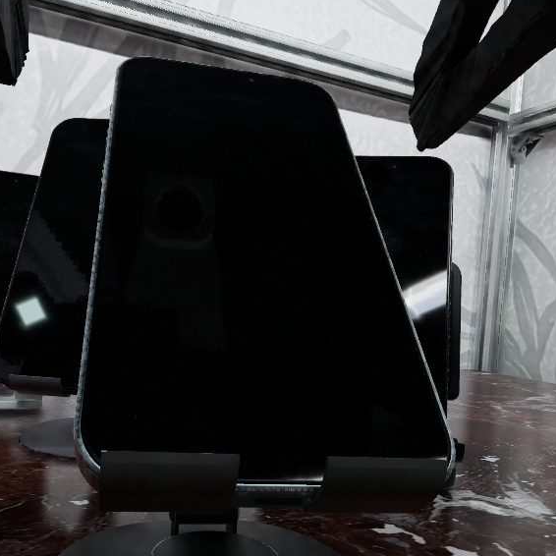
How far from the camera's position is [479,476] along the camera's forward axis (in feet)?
0.884

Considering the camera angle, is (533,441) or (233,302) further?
(533,441)

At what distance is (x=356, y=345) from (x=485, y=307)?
81.9 centimetres

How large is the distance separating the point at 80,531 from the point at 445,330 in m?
0.169

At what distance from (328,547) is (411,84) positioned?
740mm

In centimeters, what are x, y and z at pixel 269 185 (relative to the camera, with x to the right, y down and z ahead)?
(-0.3, -2.4, 15.4)

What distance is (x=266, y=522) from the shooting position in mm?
187

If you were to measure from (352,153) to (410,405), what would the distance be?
8.7 cm

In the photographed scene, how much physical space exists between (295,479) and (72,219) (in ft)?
0.688

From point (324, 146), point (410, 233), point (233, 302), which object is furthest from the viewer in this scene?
point (410, 233)

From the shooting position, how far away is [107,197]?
13.5cm

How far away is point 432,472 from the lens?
0.318 feet

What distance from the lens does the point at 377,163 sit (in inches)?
11.84

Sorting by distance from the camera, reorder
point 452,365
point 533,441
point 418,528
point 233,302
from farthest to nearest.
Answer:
point 533,441 > point 452,365 > point 418,528 > point 233,302

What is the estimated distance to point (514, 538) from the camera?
19.4cm

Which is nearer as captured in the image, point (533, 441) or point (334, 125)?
point (334, 125)

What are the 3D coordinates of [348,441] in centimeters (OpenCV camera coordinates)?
(1.3, 3.0, 10.4)

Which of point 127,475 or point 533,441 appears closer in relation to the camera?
point 127,475

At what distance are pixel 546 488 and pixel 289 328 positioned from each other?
0.662 feet

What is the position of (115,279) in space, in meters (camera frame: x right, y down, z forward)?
(-0.034, 0.000, 0.117)

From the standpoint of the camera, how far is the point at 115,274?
118 millimetres

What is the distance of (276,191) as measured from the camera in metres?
0.153

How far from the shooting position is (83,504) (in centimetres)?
18.6
